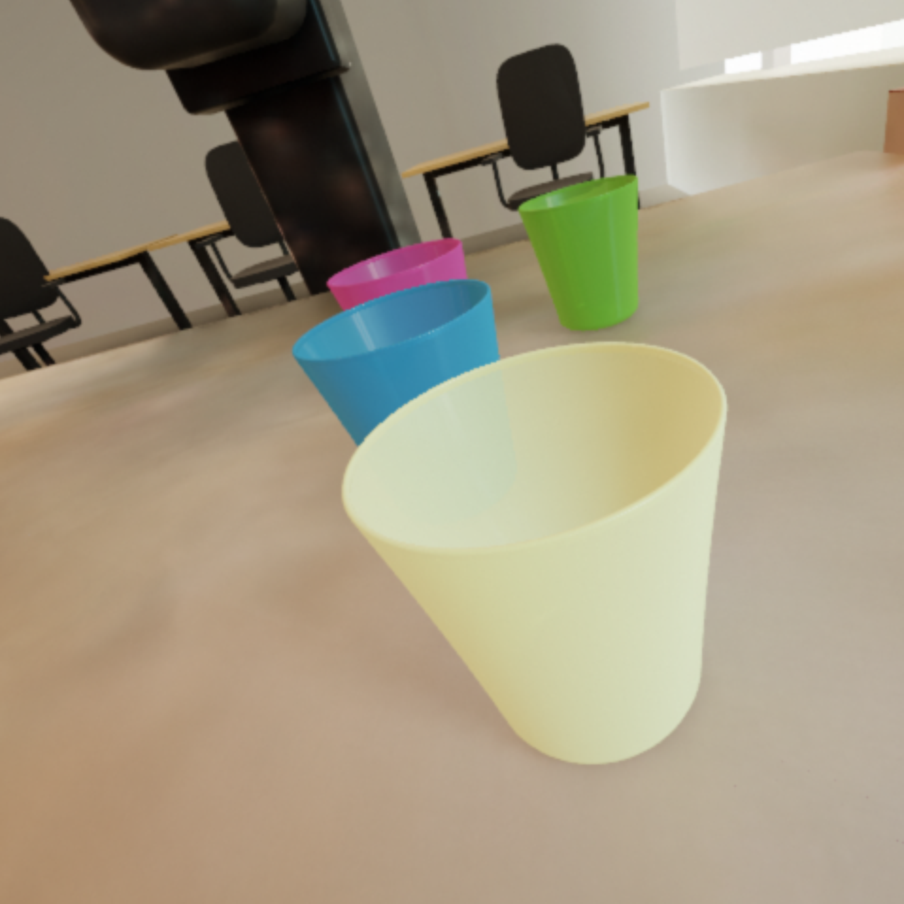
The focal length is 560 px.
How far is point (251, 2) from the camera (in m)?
0.490
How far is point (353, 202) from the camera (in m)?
0.730
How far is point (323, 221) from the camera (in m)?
0.742
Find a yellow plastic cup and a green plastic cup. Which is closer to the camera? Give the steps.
Yellow plastic cup: pixel (519, 518), depth ≈ 16.7 cm
Green plastic cup: pixel (595, 242), depth ≈ 34.8 cm
Depths: 16.7 < 34.8
Closer to the camera: yellow plastic cup
